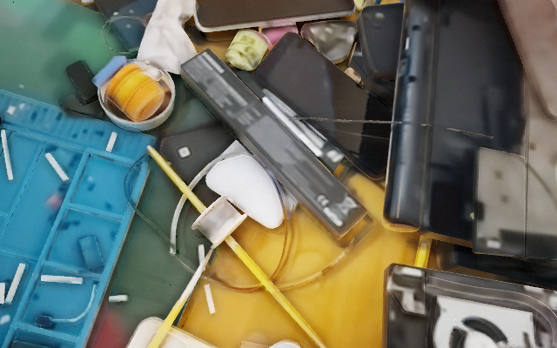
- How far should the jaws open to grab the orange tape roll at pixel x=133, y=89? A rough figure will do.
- 6 centimetres
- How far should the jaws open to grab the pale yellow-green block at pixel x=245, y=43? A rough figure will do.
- 3 centimetres
